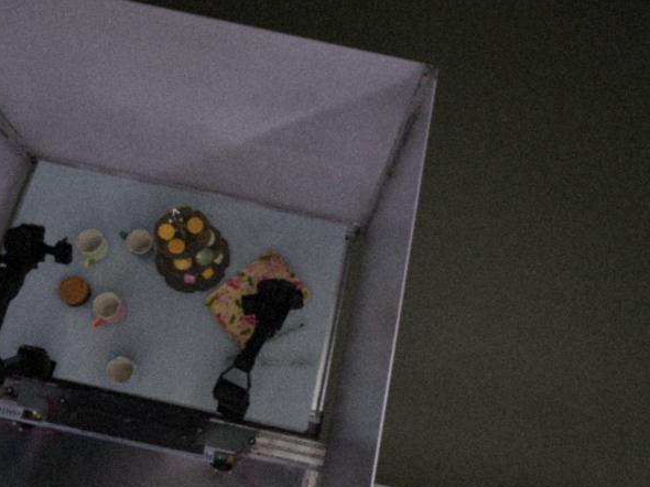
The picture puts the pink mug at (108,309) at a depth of 1.99 meters.
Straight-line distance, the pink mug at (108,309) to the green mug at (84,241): 0.24 meters.
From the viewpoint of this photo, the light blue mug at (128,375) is 1.92 meters away.
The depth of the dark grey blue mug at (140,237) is 2.03 meters.
